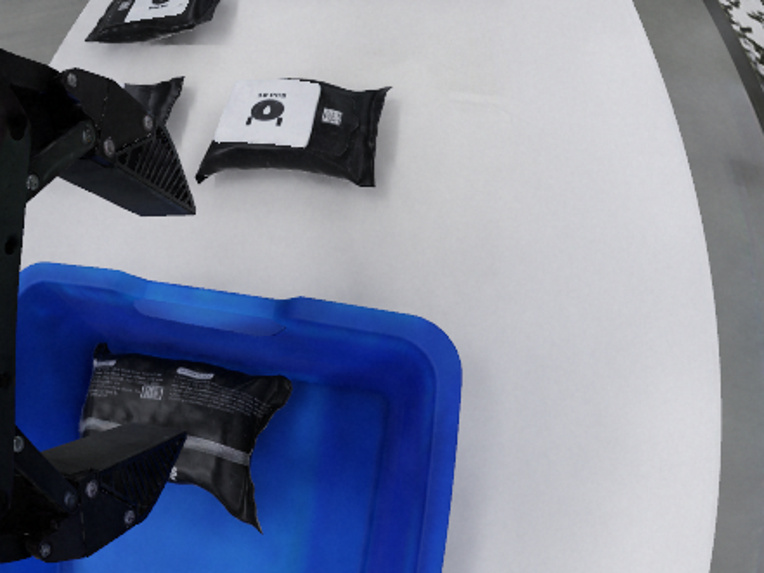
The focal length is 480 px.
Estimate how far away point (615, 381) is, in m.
0.26
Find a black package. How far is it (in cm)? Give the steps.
Position in the image: (253, 111)
Endpoints: (216, 129), (377, 133)
Size in the image = sqrt((377 - 216)^2 + (133 - 129)^2) = 161 px
Physical size ≈ 10.5 cm
Distance from the camera = focal length * physical size / size in the image = 480 * 10.5 / 161 = 31.3 cm
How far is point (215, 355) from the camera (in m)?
0.26
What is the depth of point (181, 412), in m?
0.23
